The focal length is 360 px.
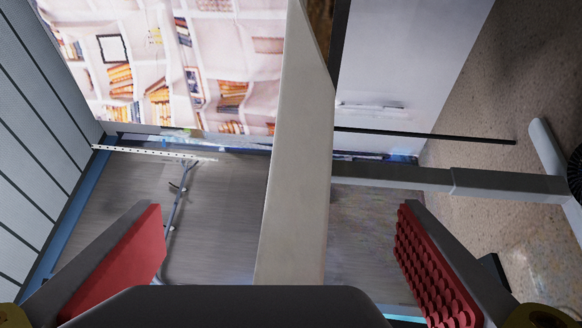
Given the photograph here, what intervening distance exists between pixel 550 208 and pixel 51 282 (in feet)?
4.915

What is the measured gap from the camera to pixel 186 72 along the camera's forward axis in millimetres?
1282

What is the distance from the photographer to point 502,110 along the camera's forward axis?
62.73 inches

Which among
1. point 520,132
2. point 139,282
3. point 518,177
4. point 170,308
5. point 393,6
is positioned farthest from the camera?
point 393,6

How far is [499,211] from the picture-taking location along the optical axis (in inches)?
61.20

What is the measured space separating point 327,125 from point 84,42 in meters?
1.374

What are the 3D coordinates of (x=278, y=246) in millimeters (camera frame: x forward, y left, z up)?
(111, 4, -25)

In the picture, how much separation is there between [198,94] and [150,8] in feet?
1.093

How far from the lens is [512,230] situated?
144.9 centimetres

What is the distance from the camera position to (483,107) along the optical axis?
1764 mm

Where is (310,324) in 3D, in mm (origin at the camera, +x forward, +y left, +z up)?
(22, -1, -10)

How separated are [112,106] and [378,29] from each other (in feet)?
4.444

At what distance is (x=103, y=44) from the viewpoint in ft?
4.025

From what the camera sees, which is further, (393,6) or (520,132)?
(393,6)

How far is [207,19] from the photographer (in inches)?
44.13

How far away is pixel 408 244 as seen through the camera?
116 mm

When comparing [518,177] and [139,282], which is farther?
[518,177]

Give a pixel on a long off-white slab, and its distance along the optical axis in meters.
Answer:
(307, 129), 0.127 meters
